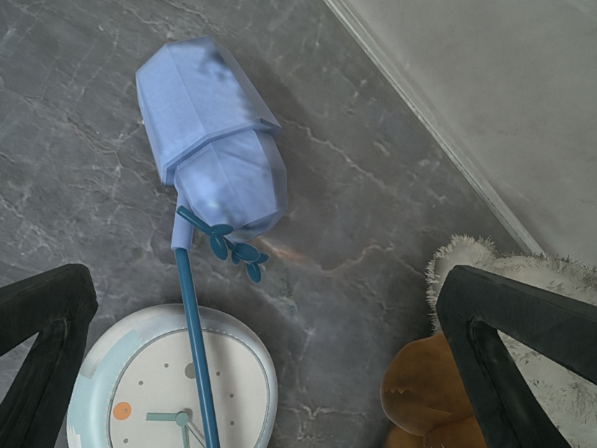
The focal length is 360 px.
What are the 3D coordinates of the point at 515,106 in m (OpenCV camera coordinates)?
(0.157, -0.086, 0.295)

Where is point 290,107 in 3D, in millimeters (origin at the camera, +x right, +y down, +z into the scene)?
(-7, -80, 254)

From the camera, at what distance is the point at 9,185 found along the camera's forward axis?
17.3 centimetres

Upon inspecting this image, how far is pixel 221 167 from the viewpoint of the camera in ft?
0.532

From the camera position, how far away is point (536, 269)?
8.78 inches

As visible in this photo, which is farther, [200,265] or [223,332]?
[200,265]

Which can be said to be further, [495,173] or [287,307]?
[495,173]

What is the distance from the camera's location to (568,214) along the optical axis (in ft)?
1.091

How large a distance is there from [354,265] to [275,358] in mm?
86

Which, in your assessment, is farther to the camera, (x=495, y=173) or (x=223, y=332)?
(x=495, y=173)

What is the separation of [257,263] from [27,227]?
125 mm

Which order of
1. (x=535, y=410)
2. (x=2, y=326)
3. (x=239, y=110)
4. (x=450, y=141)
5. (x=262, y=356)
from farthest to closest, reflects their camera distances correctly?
1. (x=450, y=141)
2. (x=262, y=356)
3. (x=239, y=110)
4. (x=535, y=410)
5. (x=2, y=326)

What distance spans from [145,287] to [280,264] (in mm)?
87

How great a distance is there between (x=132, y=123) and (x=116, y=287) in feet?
0.319

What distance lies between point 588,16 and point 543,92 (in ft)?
0.163

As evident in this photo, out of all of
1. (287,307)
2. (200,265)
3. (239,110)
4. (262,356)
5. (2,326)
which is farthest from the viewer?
(287,307)

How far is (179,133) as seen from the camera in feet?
0.530

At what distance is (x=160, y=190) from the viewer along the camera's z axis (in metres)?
0.208

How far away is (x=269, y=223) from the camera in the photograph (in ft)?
0.591

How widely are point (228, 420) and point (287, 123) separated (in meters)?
0.188

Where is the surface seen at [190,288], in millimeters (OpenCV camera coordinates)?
(-53, 31, 165)

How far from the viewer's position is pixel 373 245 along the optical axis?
0.270 meters

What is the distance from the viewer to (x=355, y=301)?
0.844 feet
